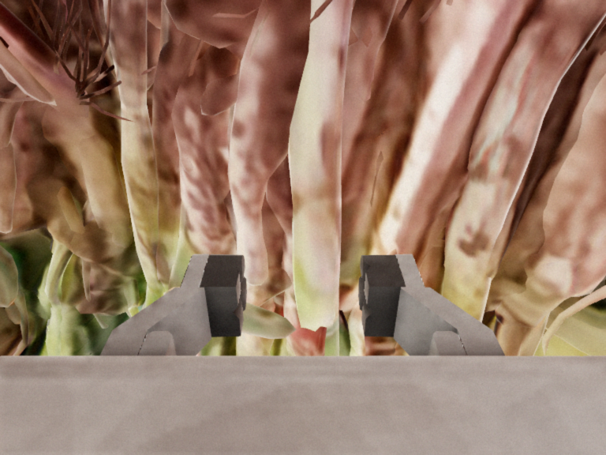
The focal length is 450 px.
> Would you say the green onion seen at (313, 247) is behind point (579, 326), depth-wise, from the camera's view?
nope
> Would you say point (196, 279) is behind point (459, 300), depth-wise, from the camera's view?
nope
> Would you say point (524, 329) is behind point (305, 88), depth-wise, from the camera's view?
yep
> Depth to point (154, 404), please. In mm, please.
74 mm
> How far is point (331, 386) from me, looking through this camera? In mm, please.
77 mm
